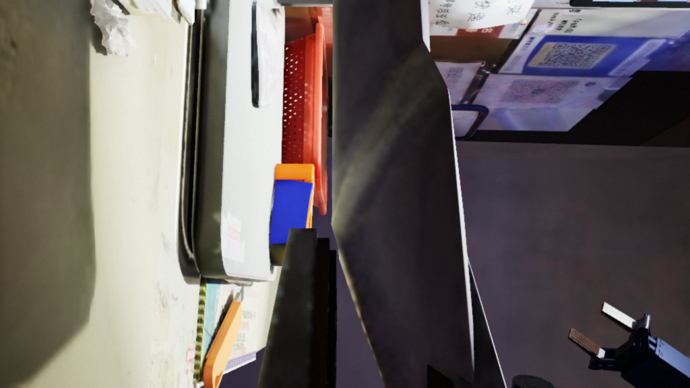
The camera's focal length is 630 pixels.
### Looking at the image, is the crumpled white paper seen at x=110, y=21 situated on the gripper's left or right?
left

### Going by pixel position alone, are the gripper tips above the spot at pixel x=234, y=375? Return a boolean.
true

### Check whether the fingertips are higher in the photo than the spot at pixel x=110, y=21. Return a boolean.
false

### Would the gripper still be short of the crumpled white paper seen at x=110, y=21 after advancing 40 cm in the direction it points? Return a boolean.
false

